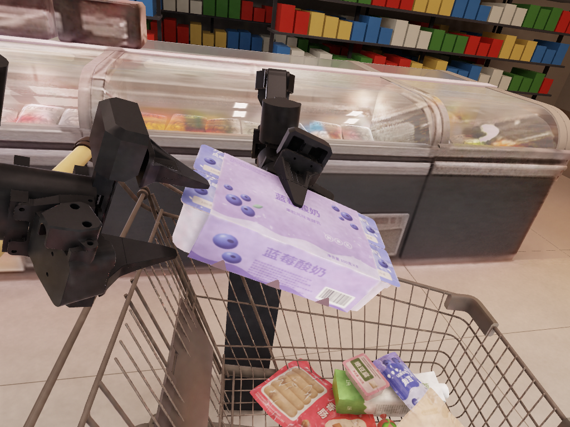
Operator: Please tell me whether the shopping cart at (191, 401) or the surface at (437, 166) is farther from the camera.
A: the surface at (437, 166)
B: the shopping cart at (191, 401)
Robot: A
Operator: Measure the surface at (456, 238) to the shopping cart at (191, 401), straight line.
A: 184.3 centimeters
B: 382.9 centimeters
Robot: A
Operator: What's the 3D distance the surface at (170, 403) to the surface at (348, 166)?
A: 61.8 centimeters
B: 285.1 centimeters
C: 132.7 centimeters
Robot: C
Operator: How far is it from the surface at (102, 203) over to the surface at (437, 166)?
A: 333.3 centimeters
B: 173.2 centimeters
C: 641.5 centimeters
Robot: B
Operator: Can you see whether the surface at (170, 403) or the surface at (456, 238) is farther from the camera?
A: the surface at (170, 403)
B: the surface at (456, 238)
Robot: B
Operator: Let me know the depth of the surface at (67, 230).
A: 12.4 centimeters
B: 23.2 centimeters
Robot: B
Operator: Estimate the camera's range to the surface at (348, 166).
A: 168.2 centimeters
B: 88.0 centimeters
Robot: A
